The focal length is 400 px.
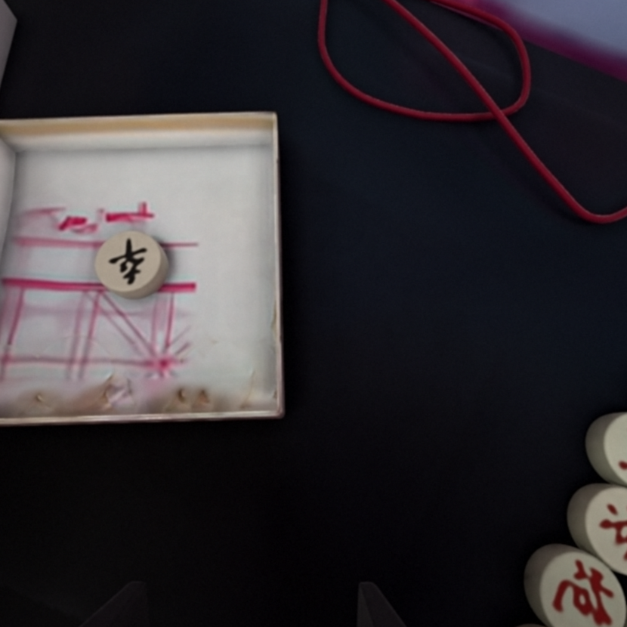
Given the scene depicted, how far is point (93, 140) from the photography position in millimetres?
169

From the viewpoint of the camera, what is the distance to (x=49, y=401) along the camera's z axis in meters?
0.145

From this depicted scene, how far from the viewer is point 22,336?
6.00 inches

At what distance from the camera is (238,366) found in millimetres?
152

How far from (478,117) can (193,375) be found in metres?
0.173

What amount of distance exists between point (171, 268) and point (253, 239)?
3.6 centimetres

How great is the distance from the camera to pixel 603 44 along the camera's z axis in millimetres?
210

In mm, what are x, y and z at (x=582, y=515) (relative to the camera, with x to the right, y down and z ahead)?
(89, 67, 138)

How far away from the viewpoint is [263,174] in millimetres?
176

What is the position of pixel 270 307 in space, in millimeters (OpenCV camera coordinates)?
(-18, -3, 160)

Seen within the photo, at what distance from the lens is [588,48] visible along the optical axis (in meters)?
0.216

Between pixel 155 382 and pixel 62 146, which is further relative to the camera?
pixel 62 146

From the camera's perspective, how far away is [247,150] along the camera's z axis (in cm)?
17.7

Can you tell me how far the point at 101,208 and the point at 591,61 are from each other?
10.39 inches

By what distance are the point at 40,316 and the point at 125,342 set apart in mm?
37

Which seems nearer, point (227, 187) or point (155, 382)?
point (155, 382)
